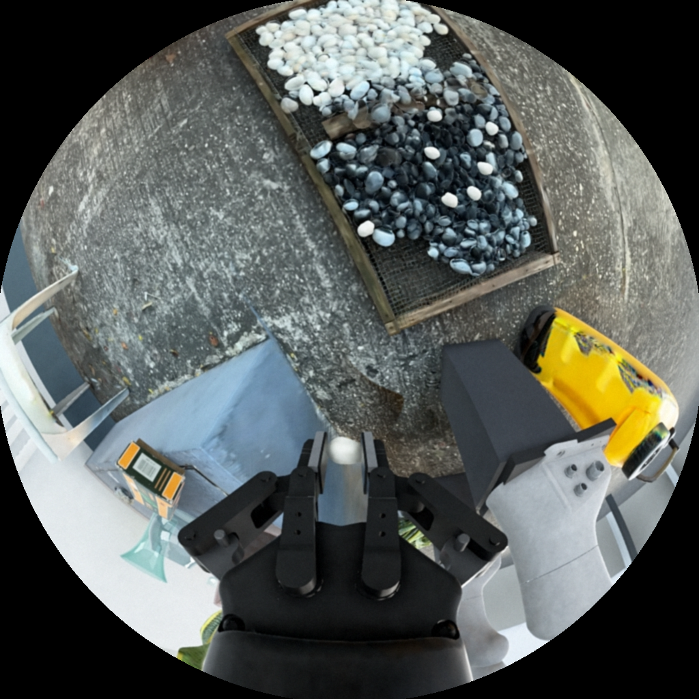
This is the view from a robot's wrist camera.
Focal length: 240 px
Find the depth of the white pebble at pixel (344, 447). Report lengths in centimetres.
about 13.8 cm

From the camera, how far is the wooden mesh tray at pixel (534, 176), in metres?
about 0.261 m

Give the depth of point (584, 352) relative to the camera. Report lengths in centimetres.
about 29.2 cm

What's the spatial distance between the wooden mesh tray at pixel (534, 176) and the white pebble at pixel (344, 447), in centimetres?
about 50.1 cm

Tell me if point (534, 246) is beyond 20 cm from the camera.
yes

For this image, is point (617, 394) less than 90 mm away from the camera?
no

